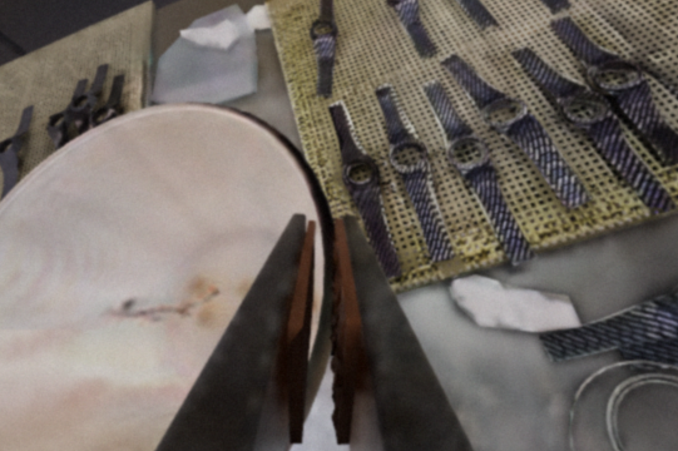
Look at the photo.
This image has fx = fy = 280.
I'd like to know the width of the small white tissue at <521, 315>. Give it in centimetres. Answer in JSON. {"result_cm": 3.4}
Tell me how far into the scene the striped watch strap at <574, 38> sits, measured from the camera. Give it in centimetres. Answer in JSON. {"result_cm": 28.8}
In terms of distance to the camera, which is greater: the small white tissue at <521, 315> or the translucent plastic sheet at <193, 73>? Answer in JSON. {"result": "translucent plastic sheet"}
